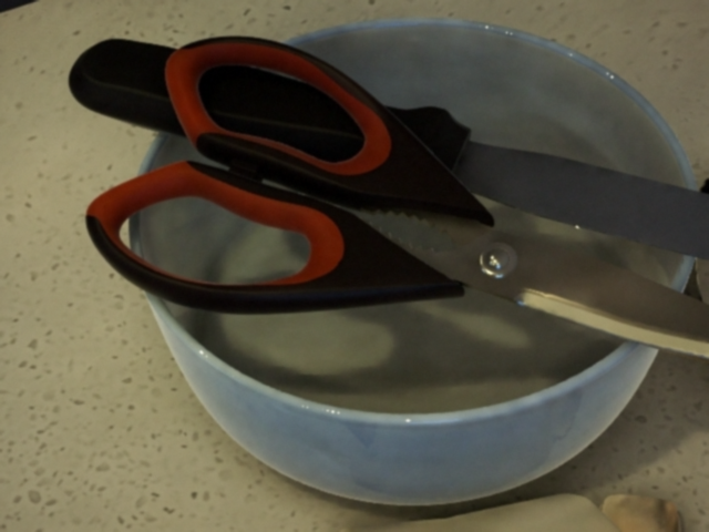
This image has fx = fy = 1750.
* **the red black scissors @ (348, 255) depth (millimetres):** 514
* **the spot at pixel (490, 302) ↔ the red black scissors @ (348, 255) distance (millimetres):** 100
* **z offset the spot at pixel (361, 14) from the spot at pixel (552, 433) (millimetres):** 208
